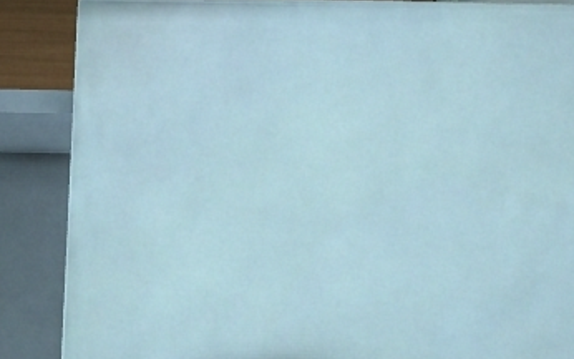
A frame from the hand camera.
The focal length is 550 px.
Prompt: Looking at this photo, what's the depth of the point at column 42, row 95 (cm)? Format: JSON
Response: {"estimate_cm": 24.1}

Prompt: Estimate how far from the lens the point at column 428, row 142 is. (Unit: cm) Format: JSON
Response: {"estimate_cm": 19.2}

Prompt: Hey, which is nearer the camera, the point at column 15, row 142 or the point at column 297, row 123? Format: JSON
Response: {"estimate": "point at column 297, row 123"}

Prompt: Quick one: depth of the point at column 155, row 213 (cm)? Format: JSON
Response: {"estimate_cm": 18.7}

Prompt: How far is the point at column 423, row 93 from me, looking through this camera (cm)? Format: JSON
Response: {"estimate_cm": 19.6}

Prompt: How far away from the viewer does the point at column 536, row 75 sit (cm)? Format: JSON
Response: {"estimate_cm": 19.7}

